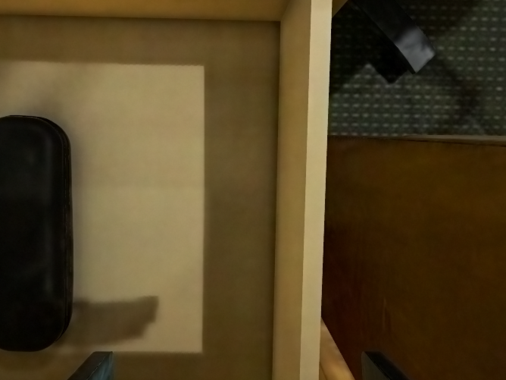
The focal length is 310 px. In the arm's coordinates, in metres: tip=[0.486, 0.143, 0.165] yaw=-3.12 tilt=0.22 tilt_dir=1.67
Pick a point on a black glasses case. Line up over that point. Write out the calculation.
Black glasses case: pixel (13, 189)
Where the gripper would land: (231, 236)
Gap right in the image ≈ -0.158 m
Gap up in the image ≈ 0.048 m
Image right, in the arm's axes = (cos(yaw), sin(yaw)) = (cos(-3.12), sin(-3.12)) = (-1.000, -0.022)
Image up, in the arm's axes = (-sin(yaw), cos(yaw)) = (0.022, -1.000)
Move = gap right * image right + gap up * image up = -0.158 * (-1.000, -0.022) + 0.048 * (0.022, -1.000) = (0.159, -0.045) m
Goal = tip + move = (0.486, 0.143) + (0.159, -0.045) = (0.645, 0.098) m
Length of the move = sqrt(0.159^2 + (-0.045)^2) = 0.165 m
Lined up to begin with (within 0.02 m)? 0.165 >= 0.02, so no
